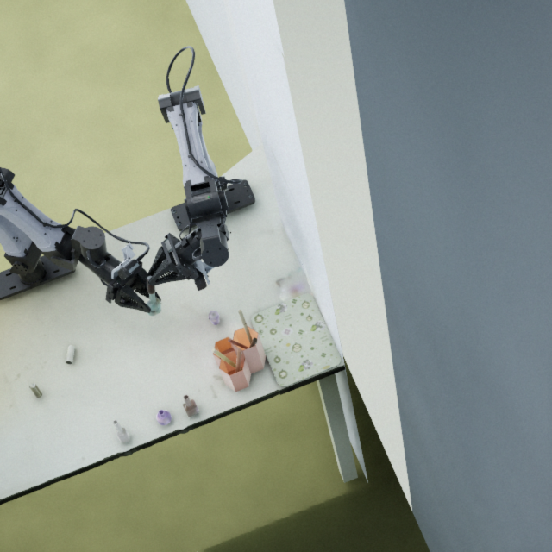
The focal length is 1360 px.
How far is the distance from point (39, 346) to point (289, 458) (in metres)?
0.89

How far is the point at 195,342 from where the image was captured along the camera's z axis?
10.237ft

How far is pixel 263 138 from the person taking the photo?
2.90m

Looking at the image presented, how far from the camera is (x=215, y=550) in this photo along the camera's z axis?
3644 millimetres

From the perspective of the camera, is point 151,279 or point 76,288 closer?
point 151,279

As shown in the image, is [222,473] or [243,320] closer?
[243,320]

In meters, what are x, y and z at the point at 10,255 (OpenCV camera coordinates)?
(-0.608, -0.046, 3.115)

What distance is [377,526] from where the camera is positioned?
361.8 cm

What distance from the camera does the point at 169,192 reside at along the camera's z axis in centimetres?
423.4

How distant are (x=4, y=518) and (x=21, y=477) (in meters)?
0.81

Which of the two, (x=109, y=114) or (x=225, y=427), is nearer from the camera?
(x=225, y=427)

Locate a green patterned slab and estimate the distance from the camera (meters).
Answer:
[285,332], 3.095 meters

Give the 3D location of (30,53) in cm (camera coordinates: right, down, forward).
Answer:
(-82.9, -75.3, 458.9)

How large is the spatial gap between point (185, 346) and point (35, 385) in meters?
0.35

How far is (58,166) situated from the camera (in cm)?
434.1

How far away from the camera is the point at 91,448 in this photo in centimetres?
302.5

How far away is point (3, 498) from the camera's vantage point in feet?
9.82

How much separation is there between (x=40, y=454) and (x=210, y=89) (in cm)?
173.3
